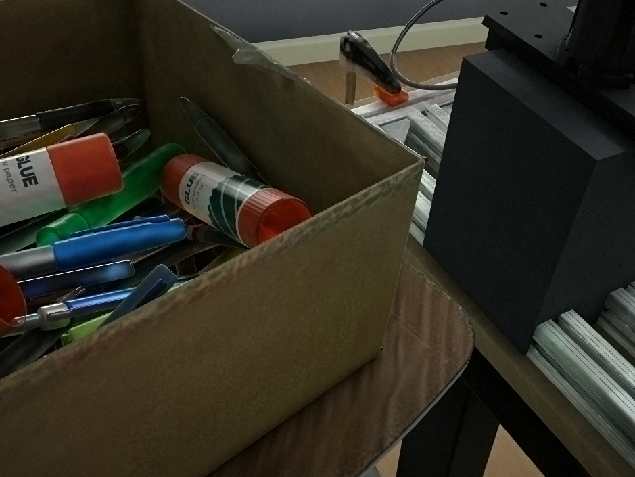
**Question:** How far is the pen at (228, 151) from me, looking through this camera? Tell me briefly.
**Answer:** Maybe 35.7 centimetres.

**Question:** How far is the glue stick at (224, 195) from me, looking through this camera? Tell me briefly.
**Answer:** Maybe 31.9 centimetres.

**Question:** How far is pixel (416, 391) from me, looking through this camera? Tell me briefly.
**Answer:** Maybe 33.4 centimetres.

